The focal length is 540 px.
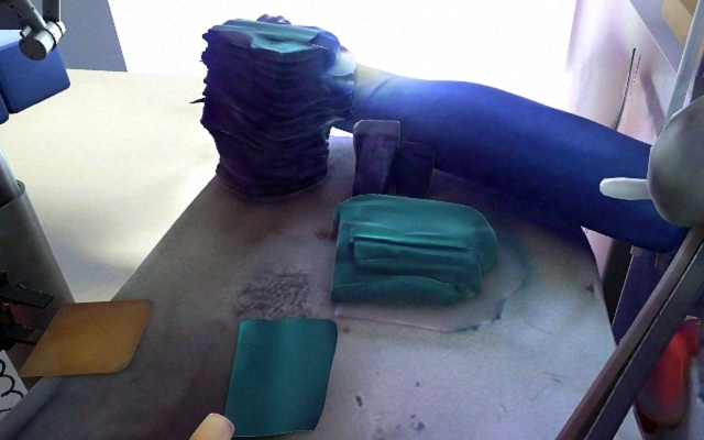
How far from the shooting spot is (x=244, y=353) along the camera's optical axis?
0.777 m

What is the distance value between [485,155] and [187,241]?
0.593 metres

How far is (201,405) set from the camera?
2.331ft

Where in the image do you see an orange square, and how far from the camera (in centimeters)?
[117, 322], 84.8 centimeters

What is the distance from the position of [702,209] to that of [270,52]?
84.3 cm

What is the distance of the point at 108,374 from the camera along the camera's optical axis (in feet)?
2.502

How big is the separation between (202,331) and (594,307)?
1.984 feet

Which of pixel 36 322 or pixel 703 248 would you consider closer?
pixel 703 248

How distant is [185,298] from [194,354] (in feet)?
0.437

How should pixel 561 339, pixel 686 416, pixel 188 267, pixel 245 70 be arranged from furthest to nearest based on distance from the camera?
pixel 245 70 > pixel 188 267 > pixel 561 339 > pixel 686 416

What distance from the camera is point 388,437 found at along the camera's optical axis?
0.658 metres

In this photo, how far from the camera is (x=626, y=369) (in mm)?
297

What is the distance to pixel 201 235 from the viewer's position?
3.434 ft

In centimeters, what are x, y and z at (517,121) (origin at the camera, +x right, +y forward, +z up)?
(30.6, 99.2, 18.2)

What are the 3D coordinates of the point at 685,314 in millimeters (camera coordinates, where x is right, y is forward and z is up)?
(176, 284, -50)

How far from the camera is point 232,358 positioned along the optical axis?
30.62 inches

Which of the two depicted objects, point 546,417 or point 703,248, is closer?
point 703,248

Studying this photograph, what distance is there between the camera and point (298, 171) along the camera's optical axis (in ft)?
3.697
